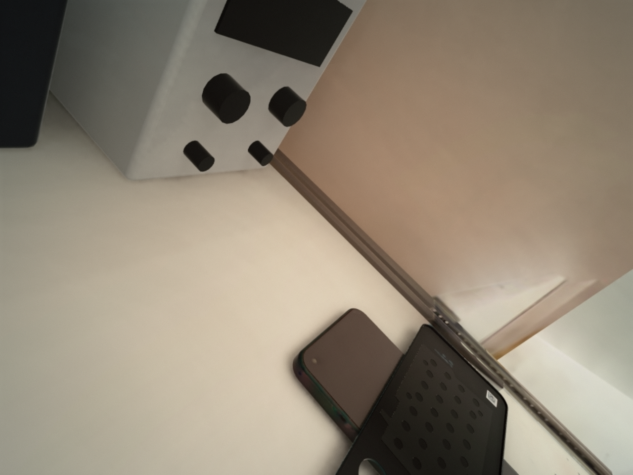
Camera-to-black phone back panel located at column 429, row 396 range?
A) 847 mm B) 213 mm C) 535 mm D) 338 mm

B

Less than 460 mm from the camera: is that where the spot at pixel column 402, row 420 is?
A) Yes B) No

A

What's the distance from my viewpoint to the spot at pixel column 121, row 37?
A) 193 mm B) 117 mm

A

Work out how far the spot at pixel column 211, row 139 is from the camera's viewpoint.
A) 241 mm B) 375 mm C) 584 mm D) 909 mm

A

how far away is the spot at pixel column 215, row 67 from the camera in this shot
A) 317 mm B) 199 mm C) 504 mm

B

